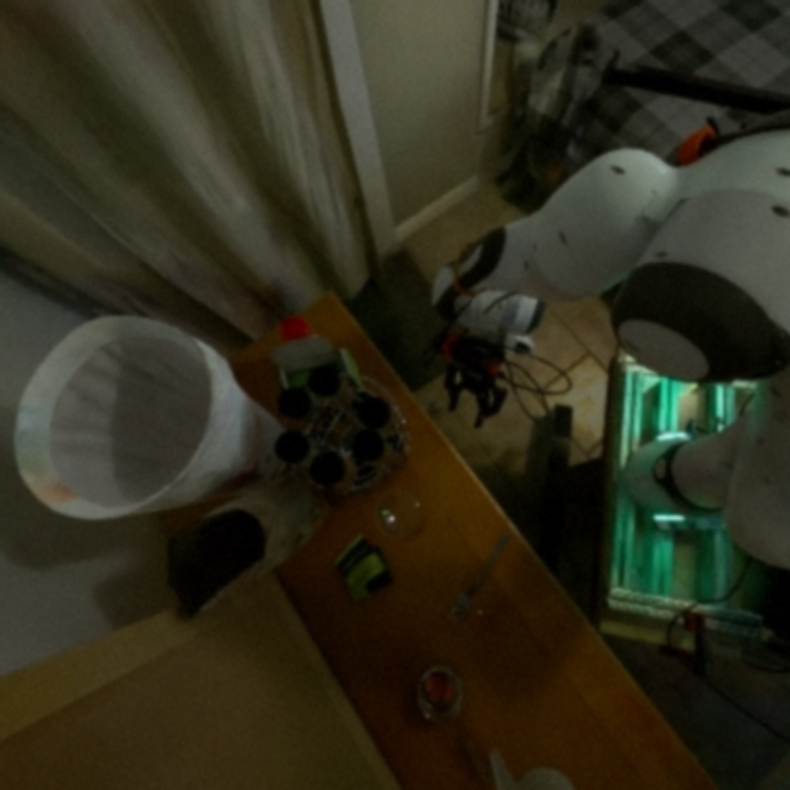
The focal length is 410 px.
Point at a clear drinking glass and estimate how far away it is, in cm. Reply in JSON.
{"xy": [395, 504], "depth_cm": 75.3}
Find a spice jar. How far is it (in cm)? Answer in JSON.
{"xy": [322, 465], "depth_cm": 54.7}
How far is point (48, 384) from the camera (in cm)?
50.0
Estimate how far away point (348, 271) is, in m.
1.587
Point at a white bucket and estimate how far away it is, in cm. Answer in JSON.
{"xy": [172, 439], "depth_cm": 69.6}
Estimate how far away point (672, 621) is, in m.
0.726
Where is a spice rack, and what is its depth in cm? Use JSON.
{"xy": [342, 449], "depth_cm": 78.1}
